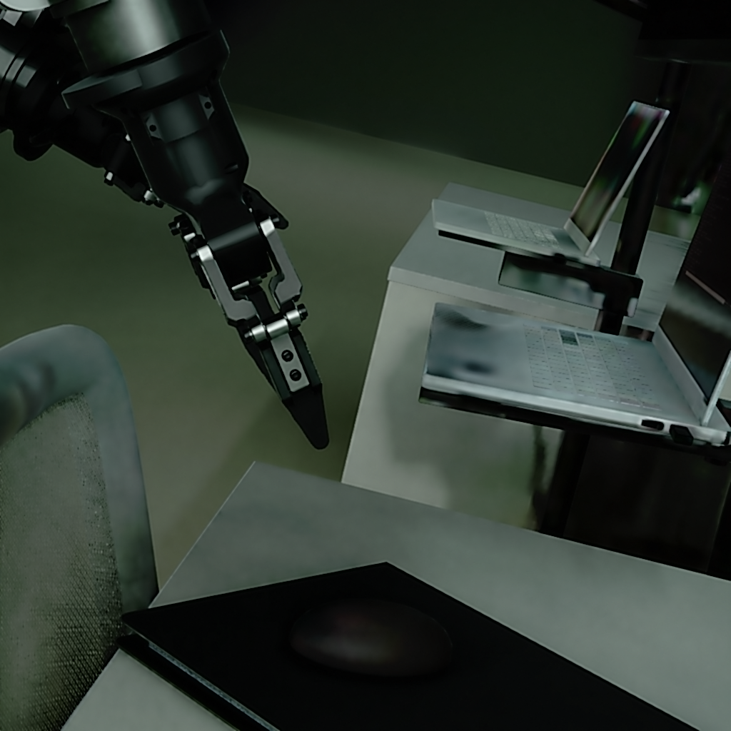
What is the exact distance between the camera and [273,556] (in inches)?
41.84

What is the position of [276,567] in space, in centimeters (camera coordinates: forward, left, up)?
(104.1, 6.3, -14.3)

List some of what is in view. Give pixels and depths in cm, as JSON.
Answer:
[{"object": "mouse", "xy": [346, 642], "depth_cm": 82.6}, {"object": "laptop", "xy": [652, 373], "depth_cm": 137.7}]

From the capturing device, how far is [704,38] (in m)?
1.261

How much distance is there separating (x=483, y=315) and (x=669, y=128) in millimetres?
897

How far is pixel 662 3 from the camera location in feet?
4.956

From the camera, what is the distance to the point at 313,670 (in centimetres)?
82.8

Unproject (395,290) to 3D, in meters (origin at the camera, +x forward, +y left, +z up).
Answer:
(2.656, -0.055, 0.136)

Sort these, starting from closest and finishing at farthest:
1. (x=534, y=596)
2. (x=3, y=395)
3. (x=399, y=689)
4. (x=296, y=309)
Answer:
(x=296, y=309) < (x=3, y=395) < (x=399, y=689) < (x=534, y=596)

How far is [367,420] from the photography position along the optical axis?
2706mm

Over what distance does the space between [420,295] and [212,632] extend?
183.3cm

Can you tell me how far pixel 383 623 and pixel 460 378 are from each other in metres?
0.406

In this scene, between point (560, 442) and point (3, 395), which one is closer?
point (3, 395)

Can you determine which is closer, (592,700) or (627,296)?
(592,700)

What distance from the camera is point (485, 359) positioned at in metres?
1.306

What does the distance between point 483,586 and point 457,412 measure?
158.2 cm

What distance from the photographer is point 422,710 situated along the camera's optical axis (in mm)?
807

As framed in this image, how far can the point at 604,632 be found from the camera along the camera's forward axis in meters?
1.070
